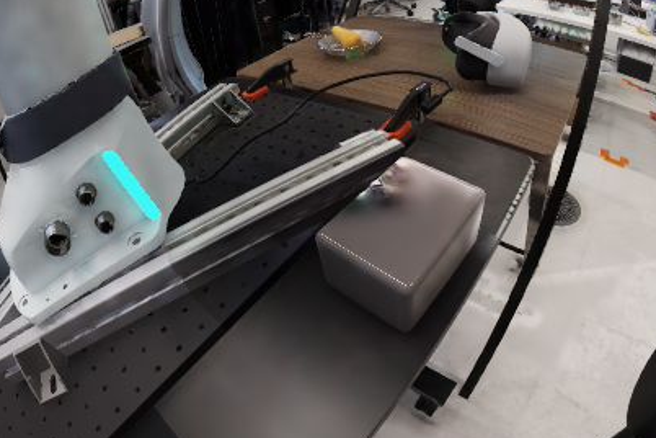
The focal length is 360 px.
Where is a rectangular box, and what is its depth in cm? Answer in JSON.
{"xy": [371, 239], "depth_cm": 23.8}
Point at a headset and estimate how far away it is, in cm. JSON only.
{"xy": [493, 46], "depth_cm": 46.2}
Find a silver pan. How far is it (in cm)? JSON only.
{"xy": [374, 36], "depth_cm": 72.0}
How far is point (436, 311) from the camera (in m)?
0.260
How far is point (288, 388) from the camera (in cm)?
22.5
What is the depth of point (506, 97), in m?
0.503
